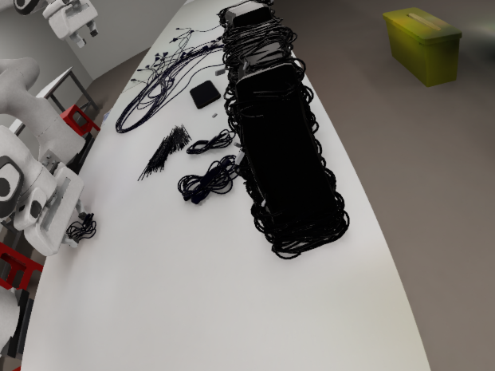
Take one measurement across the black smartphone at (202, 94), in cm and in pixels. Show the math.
Real size: about 7.0 cm
Opposite edges: (193, 100), (216, 88)
Size in the image = sqrt((216 - 193)^2 + (100 - 88)^2) = 26 px
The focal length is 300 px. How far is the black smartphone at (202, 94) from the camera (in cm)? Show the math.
Distance from the camera = focal length * real size / size in the image = 300 * 7.0 / 26 = 80.8 cm
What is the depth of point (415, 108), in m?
1.543
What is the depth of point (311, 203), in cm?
35.2
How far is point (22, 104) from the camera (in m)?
0.647
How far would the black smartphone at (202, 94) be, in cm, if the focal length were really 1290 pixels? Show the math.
Distance from the camera = focal length * real size / size in the image = 1290 * 7.0 / 26 = 347.3 cm
